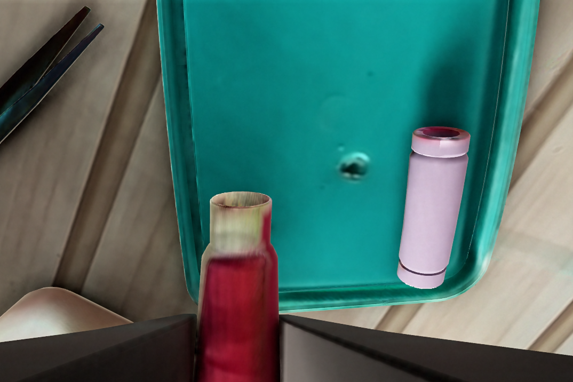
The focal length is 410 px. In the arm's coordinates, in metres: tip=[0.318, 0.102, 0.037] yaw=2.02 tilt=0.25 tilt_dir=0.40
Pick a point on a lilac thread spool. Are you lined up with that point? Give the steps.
Lilac thread spool: pixel (430, 209)
Where the gripper would land: (237, 213)
Offset right in the image ≈ 0.051 m
Offset up in the image ≈ 0.009 m
Image right, in the arm's axes = (cos(yaw), sin(yaw)) = (cos(2.02), sin(2.02)) = (-0.434, 0.901)
Image up, in the arm's axes = (-sin(yaw), cos(yaw)) = (-0.901, -0.434)
Move = offset right × image right + offset up × image up = 0.051 × (-0.434, 0.901) + 0.009 × (-0.901, -0.434) = (-0.030, 0.042) m
Goal = tip + move = (0.318, 0.102) + (-0.030, 0.042) = (0.288, 0.144) m
Distance to move = √((-0.030)² + 0.042²) = 0.052 m
Lined up (within 0.02 m)? 0.052 ≥ 0.02, so no
